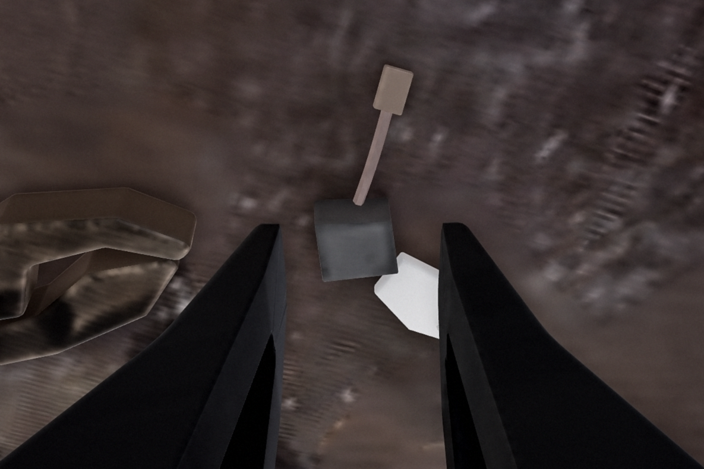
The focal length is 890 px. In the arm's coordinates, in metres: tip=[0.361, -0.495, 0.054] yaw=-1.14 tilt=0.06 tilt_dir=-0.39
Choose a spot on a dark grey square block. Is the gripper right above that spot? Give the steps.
Dark grey square block: pixel (358, 230)
Going straight down, the gripper lands at: (360, 228)
Error right in the picture: about -0.001 m
Error up in the picture: about 0.000 m
Picture right, in the arm's axes = (cos(yaw), sin(yaw)) = (cos(-1.14), sin(-1.14)) = (0.418, -0.909)
Picture up, in the arm's axes = (-sin(yaw), cos(yaw)) = (0.909, 0.418)
Move = error right * picture right + error up * picture up = -0.001 * (0.418, -0.909) + 0.000 * (0.909, 0.418) = (0.000, 0.001) m
New position = tip + move = (0.361, -0.495) + (0.000, 0.001) = (0.361, -0.494) m
Distance to move = sqrt(0.000^2 + 0.001^2) = 0.001 m
Lined up (within 0.02 m)? 0.001 < 0.02, so yes
